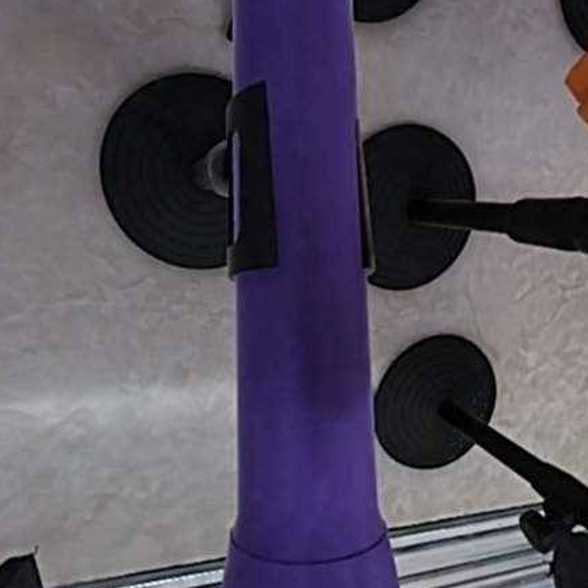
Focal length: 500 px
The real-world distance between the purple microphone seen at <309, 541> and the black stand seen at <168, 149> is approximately 9 in.
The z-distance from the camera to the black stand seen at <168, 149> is 11 in.
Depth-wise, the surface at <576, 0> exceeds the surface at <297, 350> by 10 in.
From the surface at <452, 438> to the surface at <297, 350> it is 13 in.
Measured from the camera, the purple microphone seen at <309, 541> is 4 in away.
